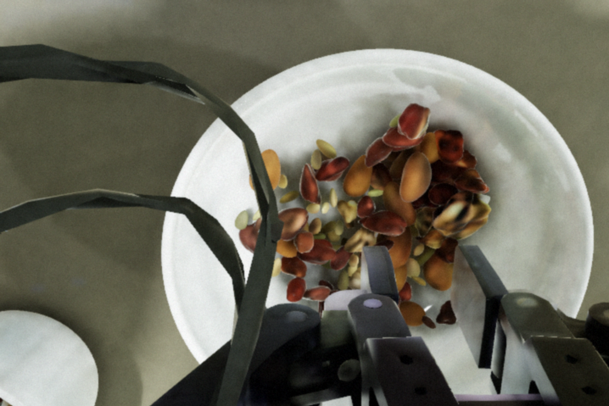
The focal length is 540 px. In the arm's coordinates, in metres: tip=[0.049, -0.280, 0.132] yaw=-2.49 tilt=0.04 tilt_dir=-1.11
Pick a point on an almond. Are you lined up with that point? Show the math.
Almond: pixel (352, 183)
Spot straight below the gripper: (384, 204)
Gap right in the image ≈ -0.016 m
Gap up in the image ≈ 0.011 m
Image right, in the arm's axes = (cos(yaw), sin(yaw)) = (cos(-2.49), sin(-2.49)) = (-0.795, -0.606)
Image up, in the arm's axes = (-sin(yaw), cos(yaw)) = (0.606, -0.795)
Move = gap right × image right + gap up × image up = -0.016 × (-0.795, -0.606) + 0.011 × (0.606, -0.795) = (0.019, 0.001) m
Goal = tip + move = (0.049, -0.280) + (0.019, 0.001) = (0.068, -0.279) m
Length of the move = √(0.019² + 0.001²) = 0.019 m
Lined up (within 0.02 m)? 0.019 < 0.02, so yes
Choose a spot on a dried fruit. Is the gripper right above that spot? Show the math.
Dried fruit: pixel (343, 254)
Spot straight below the gripper: (384, 204)
Gap right in the image ≈ -0.020 m
Gap up in the image ≈ -0.023 m
Image right, in the arm's axes = (cos(yaw), sin(yaw)) = (cos(-2.49), sin(-2.49)) = (-0.795, -0.606)
Image up, in the arm's axes = (-sin(yaw), cos(yaw)) = (0.606, -0.795)
Move = gap right × image right + gap up × image up = -0.020 × (-0.795, -0.606) + (-0.023) × (0.606, -0.795) = (0.002, 0.030) m
Goal = tip + move = (0.049, -0.280) + (0.002, 0.030) = (0.051, -0.250) m
Length of the move = √(0.002² + 0.030²) = 0.030 m
Lined up (within 0.02 m)? 0.030 ≥ 0.02, so no
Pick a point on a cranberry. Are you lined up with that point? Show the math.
Cranberry: pixel (452, 162)
Spot straight below the gripper: (384, 204)
Gap right in the image ≈ 0.027 m
Gap up in the image ≈ 0.022 m
Image right, in the arm's axes = (cos(yaw), sin(yaw)) = (cos(-2.49), sin(-2.49)) = (-0.795, -0.606)
Image up, in the arm's axes = (-sin(yaw), cos(yaw)) = (0.606, -0.795)
Move = gap right × image right + gap up × image up = 0.027 × (-0.795, -0.606) + 0.022 × (0.606, -0.795) = (-0.008, -0.034) m
Goal = tip + move = (0.049, -0.280) + (-0.008, -0.034) = (0.041, -0.314) m
Length of the move = √((-0.008)² + (-0.034)²) = 0.035 m
Lined up (within 0.02 m)? 0.035 ≥ 0.02, so no
